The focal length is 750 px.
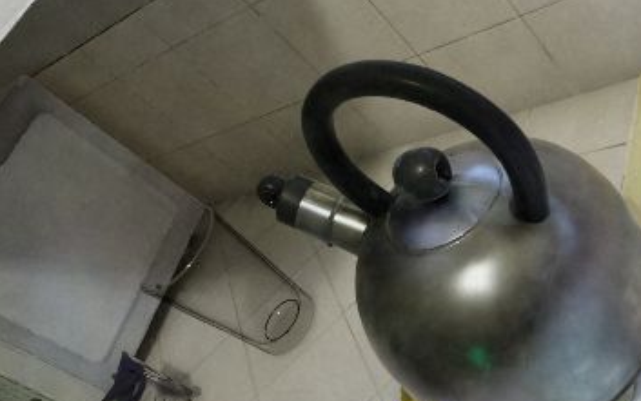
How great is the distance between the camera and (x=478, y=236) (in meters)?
0.400

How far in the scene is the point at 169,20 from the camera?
0.753 m

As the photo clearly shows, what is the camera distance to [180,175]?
998mm

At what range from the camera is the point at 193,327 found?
858 mm

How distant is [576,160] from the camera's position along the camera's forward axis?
434mm

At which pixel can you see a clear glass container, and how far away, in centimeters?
(195, 269), 62.5 centimeters

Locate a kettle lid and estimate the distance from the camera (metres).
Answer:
[449,209], 0.415 metres

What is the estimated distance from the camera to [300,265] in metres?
0.780

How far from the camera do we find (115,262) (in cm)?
88.1

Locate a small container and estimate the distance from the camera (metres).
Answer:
(146, 398), 0.728 metres

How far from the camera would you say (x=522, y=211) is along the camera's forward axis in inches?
15.36
